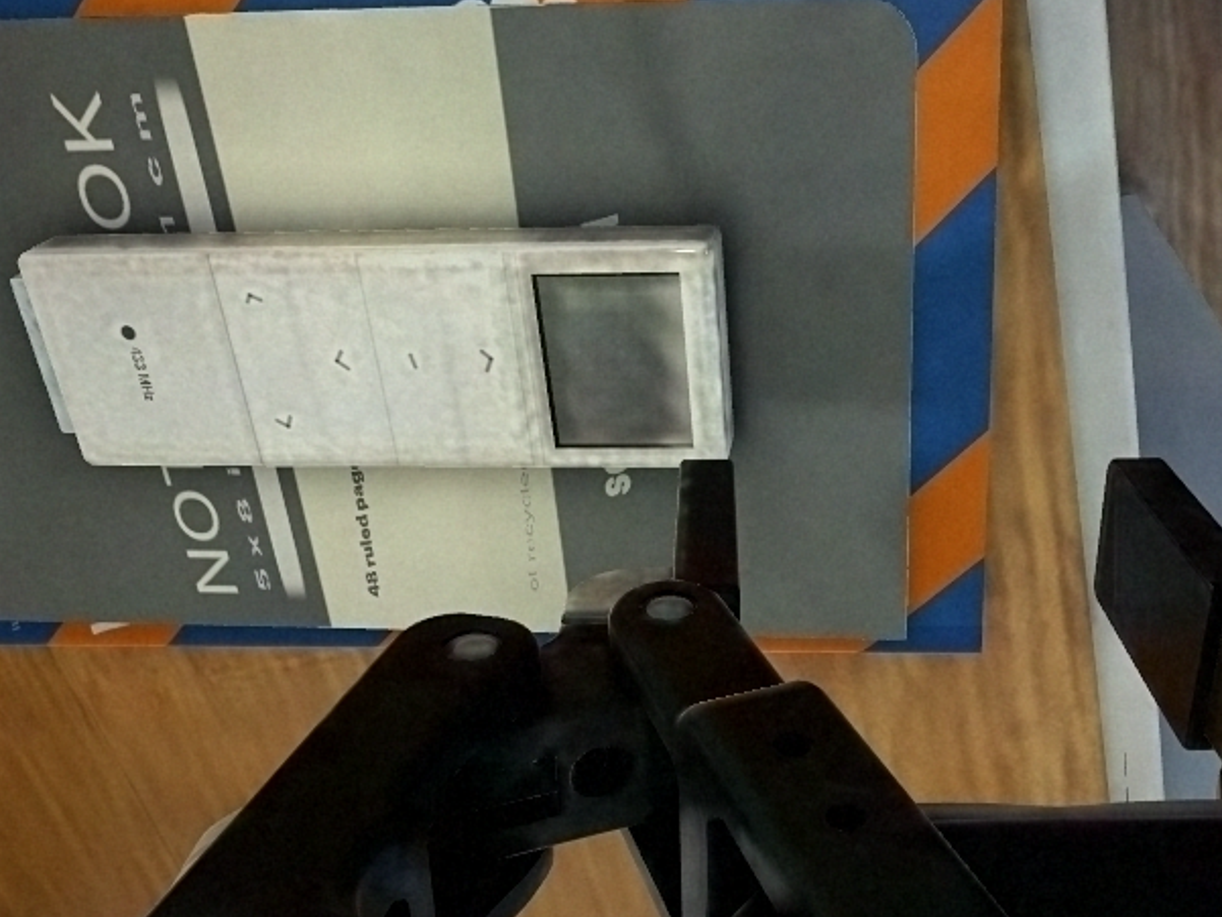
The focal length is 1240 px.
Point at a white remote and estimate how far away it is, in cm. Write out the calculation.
Position in the image: (190, 326)
Edges: (36, 355), (727, 345)
Size in the image = √((727 - 36)² + (355 - 345)²) = 691 px
True size ≈ 13.2 cm
Distance = focal length × true size / size in the image = 1240 × 13.2 / 691 = 23.7 cm
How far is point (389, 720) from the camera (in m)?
0.10
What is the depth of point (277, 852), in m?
0.09
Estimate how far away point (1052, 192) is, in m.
0.26
